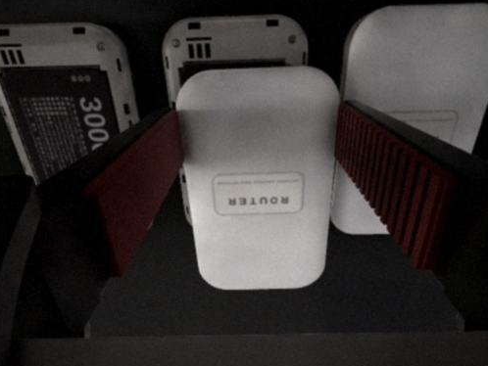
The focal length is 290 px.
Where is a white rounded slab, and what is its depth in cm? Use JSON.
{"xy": [274, 147], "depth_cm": 11.8}
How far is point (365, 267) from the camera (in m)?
0.193
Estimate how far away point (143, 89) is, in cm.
14.6
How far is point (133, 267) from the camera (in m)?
0.197
